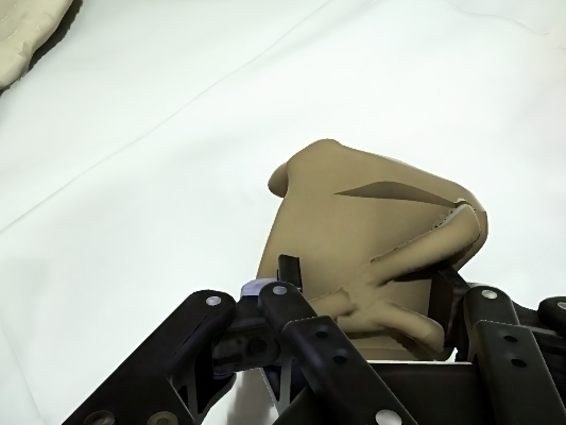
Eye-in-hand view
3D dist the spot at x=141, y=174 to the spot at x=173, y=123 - 6.7 cm
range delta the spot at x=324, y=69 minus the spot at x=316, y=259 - 19.8 cm
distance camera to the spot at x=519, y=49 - 31.7 cm
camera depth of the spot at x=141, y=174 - 31.2 cm
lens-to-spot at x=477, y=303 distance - 12.0 cm
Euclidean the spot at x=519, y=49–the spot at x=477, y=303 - 27.0 cm
